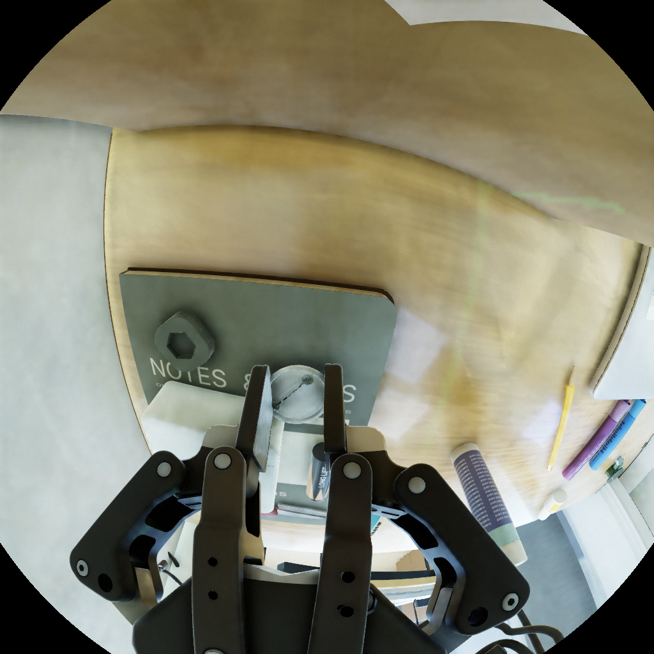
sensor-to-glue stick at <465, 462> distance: 14.8 cm
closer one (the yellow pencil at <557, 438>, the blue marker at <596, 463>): the yellow pencil
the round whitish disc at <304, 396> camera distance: 11.1 cm
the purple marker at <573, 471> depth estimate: 18.5 cm
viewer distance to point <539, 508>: 25.7 cm
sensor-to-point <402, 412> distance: 14.5 cm
